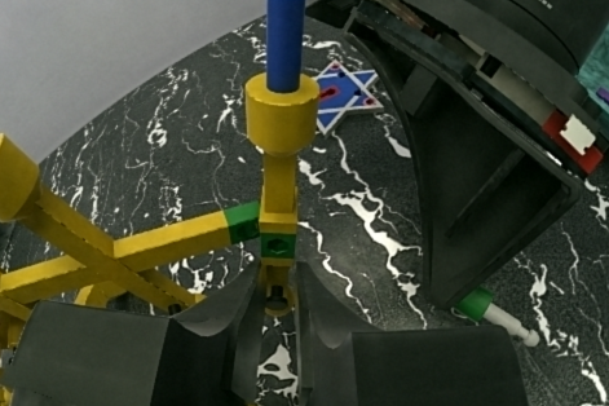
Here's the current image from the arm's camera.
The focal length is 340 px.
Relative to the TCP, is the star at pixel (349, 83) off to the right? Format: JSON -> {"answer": true}
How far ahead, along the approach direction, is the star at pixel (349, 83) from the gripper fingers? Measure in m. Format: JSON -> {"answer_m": 0.20}
